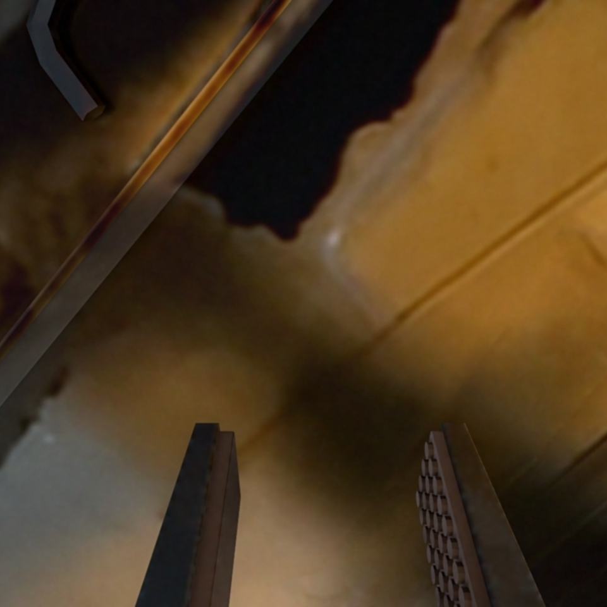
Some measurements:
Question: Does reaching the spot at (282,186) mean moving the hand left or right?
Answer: I'd say left.

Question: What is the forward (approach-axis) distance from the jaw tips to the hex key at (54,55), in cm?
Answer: Approx. 5.5 centimeters.

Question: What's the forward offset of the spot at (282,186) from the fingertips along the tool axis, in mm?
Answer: Around 58 millimeters to go.

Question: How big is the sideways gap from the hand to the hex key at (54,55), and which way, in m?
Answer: Probably 0.058 meters left.

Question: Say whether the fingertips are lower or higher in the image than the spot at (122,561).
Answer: In the image, the fingertips appear higher than the spot at (122,561).

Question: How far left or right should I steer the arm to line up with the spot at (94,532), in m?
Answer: Maybe 0.064 meters left.

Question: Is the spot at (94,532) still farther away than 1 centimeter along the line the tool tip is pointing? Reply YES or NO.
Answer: YES

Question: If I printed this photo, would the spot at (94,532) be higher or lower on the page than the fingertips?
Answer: In the photo, the spot at (94,532) appears lower than the fingertips.

